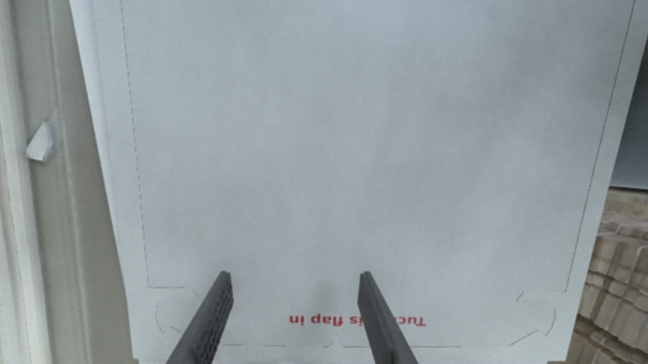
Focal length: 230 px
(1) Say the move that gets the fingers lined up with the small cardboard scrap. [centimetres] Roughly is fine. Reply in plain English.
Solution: Translate 21 cm left and 9 cm up.
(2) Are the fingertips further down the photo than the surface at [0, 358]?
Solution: No.
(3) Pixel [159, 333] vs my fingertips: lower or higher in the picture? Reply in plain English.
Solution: In the picture, pixel [159, 333] appears lower than the fingertips.
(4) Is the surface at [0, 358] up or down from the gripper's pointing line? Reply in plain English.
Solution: Move down.
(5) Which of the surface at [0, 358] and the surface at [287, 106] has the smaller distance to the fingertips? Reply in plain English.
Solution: The surface at [287, 106] is the nearer one.
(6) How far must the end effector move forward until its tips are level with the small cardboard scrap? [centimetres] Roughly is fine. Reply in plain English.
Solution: Still 8 cm.
